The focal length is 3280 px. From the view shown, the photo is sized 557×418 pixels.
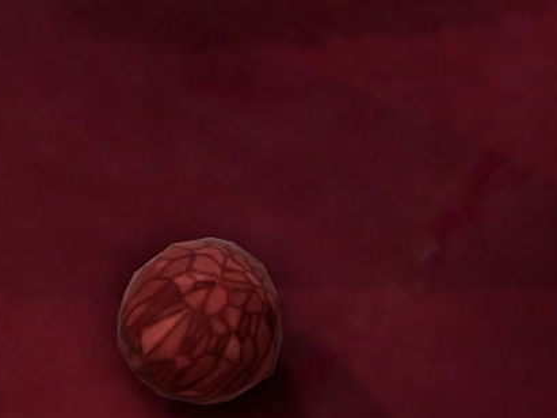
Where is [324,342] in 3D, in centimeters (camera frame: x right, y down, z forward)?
(0.7, 2.1, 51.6)

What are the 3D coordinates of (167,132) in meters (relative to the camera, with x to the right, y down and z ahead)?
(-0.018, -0.012, 0.528)

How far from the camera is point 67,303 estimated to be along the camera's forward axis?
1.663 feet

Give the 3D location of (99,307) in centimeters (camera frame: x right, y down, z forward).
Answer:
(-2.8, 1.5, 50.8)

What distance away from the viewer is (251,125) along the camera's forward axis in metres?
0.533

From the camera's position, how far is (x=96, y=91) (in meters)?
0.528

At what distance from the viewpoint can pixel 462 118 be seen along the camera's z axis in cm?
54.2

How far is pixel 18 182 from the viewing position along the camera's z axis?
51.5 centimetres

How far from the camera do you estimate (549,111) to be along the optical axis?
54.5 centimetres

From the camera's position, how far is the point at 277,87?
1.764 ft

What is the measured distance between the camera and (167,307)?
492 mm

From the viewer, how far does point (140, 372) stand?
0.498 meters
